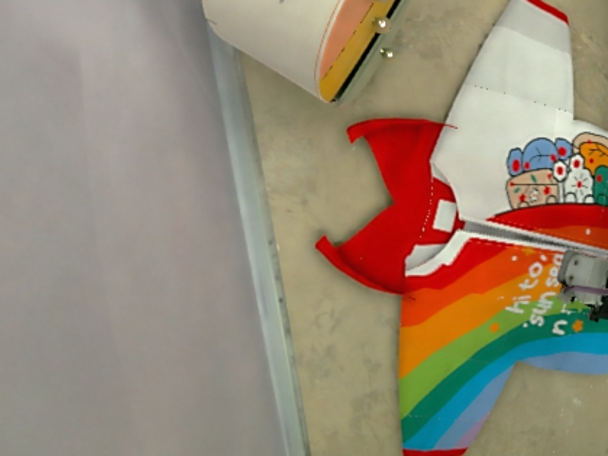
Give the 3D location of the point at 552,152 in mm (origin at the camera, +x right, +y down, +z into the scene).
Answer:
(372, -91, 501)

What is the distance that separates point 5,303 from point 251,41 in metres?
0.361

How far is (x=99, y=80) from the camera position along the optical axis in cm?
28.9

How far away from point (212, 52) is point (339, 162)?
29.3cm

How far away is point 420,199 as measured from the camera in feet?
1.784

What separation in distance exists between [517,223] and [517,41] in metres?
0.271

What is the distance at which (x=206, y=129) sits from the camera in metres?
0.528

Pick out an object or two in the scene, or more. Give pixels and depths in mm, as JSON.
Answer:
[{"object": "cream cylinder", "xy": [335, 3], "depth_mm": 318}]

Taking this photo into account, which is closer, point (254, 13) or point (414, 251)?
point (254, 13)

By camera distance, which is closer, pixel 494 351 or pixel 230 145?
pixel 494 351

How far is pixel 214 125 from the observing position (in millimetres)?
567

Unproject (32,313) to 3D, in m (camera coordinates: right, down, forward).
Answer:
(-0.157, 0.059, 0.192)

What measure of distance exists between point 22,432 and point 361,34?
1.559 feet

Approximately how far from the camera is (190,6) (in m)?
0.544

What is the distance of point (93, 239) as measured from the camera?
26.2cm

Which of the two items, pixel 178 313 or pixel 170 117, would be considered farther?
pixel 170 117

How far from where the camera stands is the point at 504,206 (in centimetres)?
51.7

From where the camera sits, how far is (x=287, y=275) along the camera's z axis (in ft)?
1.936
